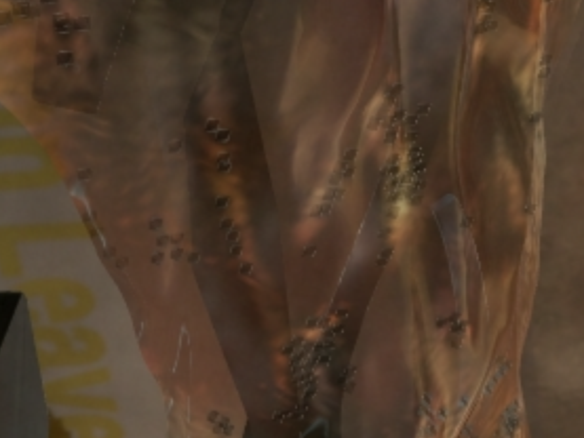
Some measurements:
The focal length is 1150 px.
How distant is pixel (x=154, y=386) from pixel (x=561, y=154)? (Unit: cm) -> 8.1 centimeters
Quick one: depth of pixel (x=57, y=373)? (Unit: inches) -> 8.0 inches
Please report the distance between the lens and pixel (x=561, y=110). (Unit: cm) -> 18.2 centimeters
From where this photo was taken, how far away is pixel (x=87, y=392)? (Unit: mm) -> 205 millimeters
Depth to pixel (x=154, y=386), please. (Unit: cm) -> 20.4 centimeters
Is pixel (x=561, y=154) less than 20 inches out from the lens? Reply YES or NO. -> YES
